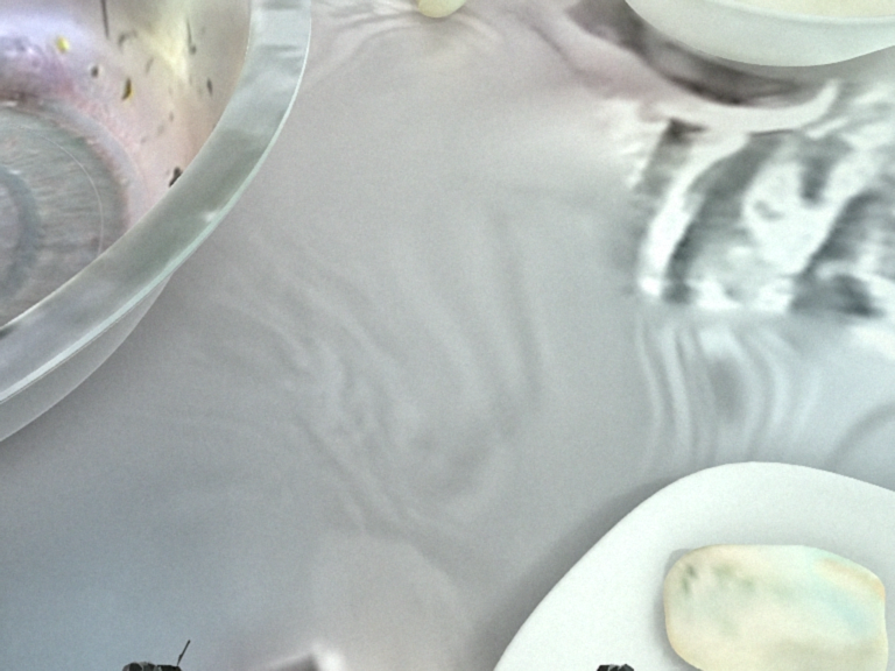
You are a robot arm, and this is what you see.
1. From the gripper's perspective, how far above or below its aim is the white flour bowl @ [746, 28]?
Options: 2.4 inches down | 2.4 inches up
2.4 inches up
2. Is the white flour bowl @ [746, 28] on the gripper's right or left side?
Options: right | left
right
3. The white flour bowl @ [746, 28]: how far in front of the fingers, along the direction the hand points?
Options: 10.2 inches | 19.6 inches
10.2 inches
